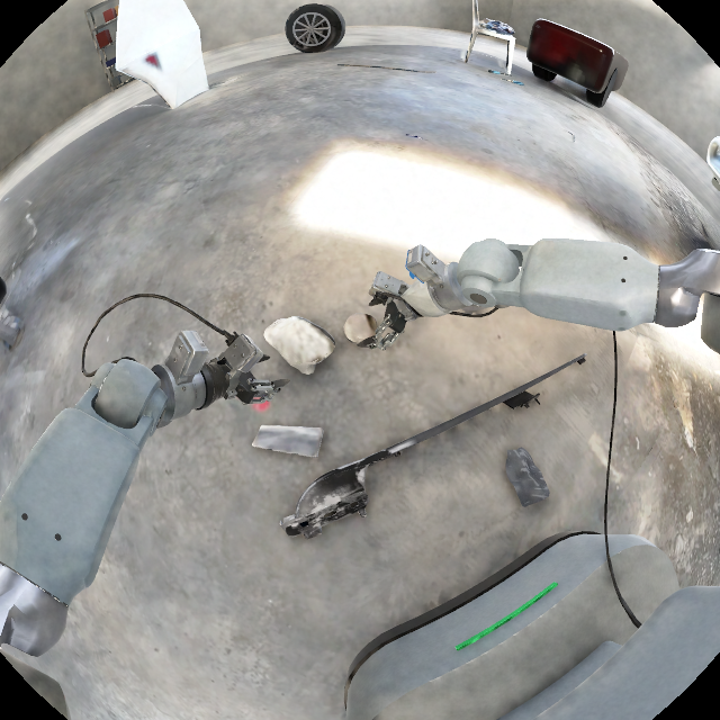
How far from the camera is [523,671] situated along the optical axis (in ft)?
0.698

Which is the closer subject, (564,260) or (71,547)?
(71,547)

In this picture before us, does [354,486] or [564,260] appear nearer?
[564,260]

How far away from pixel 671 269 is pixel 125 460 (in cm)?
59.4

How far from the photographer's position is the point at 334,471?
21.85 inches

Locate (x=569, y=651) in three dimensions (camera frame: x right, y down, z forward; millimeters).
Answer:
(261, 363, 213)

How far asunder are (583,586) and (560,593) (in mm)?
32

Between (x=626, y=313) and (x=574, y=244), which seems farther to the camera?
(x=574, y=244)

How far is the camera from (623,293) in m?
0.261

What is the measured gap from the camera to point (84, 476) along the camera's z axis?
18.5 centimetres

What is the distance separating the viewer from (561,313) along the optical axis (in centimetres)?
34.4

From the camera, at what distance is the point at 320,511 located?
0.516 metres

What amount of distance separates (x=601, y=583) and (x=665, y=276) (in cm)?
38.7

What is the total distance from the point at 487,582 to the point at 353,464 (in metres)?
0.328

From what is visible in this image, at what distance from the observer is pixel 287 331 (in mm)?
654

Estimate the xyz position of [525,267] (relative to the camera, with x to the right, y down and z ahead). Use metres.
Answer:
(0.219, -0.122, 0.370)

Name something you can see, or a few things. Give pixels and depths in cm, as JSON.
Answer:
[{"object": "large off-white chunk", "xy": [291, 333], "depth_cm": 65.1}, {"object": "tapered grey metal slab", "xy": [313, 438], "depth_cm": 59.1}, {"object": "crumpled dark grey sheet", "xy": [521, 465], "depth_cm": 56.7}]

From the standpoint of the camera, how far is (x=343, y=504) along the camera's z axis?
20.73 inches
